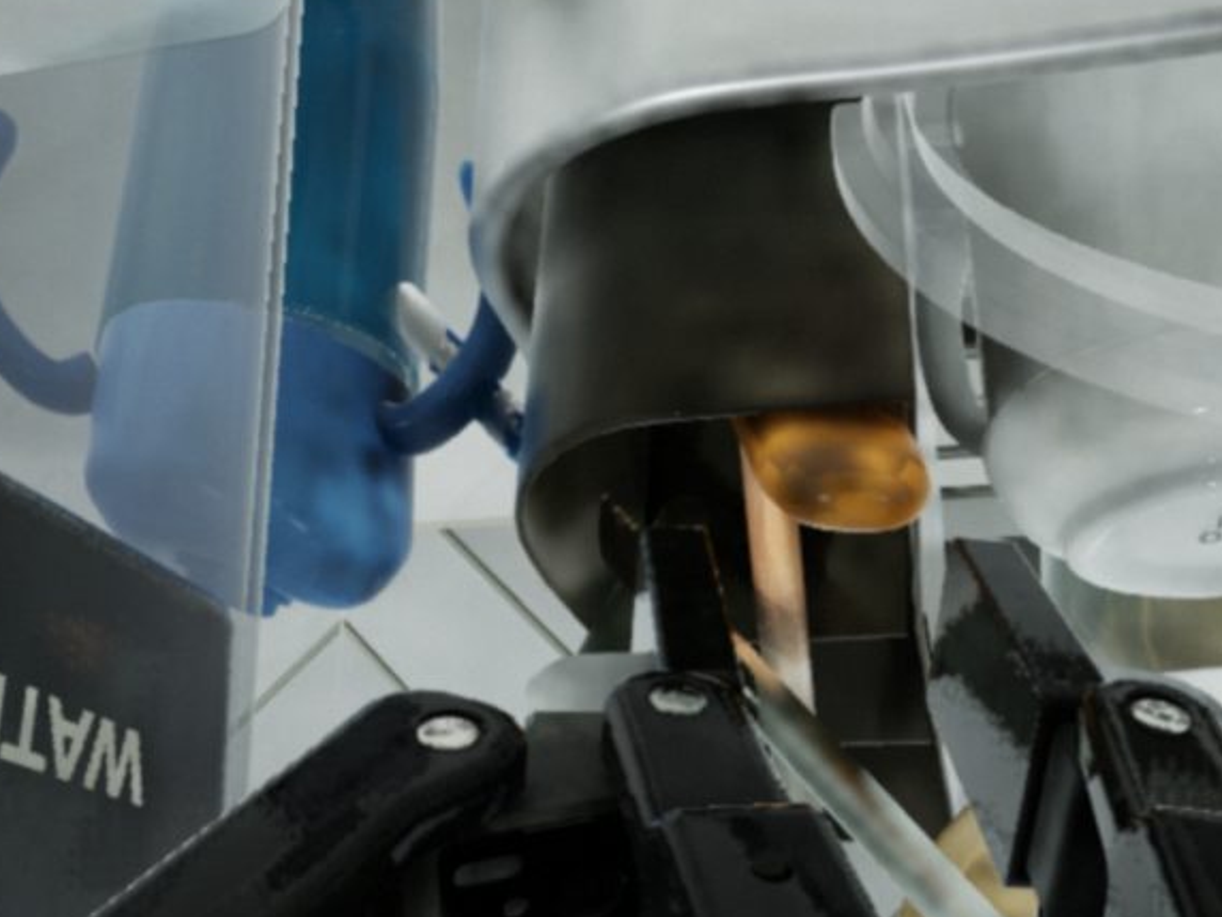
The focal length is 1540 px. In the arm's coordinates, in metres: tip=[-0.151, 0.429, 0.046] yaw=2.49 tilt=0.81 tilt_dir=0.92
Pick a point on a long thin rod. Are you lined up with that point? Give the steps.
Long thin rod: pixel (951, 890)
Going straight down, the gripper lands at: (811, 506)
Error right in the picture ≈ 0.033 m
Error up in the picture ≈ -0.064 m
Picture right, in the arm's axes = (cos(yaw), sin(yaw)) = (cos(2.49), sin(2.49)) = (-0.795, 0.606)
Picture up, in the arm's axes = (-sin(yaw), cos(yaw)) = (-0.606, -0.795)
Move = error right · picture right + error up · picture up = 0.033 · (-0.795, 0.606) + (-0.064) · (-0.606, -0.795) = (0.013, 0.071) m
New position = tip + move = (-0.151, 0.429) + (0.013, 0.071) = (-0.138, 0.500) m
Length of the move = √(0.013² + 0.071²) = 0.072 m
Lined up (within 0.02 m)? 0.072 ≥ 0.02, so no
